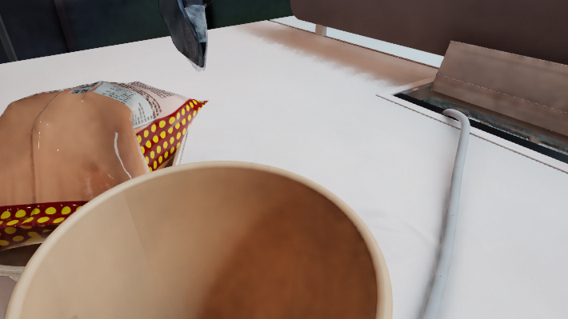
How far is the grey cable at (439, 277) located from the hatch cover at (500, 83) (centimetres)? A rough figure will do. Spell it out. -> Thirty-four centimetres.
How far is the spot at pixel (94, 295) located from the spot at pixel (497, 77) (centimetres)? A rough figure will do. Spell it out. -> Fifty-one centimetres.
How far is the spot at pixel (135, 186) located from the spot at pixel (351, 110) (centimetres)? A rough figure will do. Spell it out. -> Thirty-eight centimetres.
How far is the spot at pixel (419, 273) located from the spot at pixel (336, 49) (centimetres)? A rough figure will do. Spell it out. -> Fifty-two centimetres.
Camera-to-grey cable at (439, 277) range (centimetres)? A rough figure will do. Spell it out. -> Twenty-three centimetres.
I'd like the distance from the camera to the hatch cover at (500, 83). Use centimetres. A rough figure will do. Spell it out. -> Forty-seven centimetres.
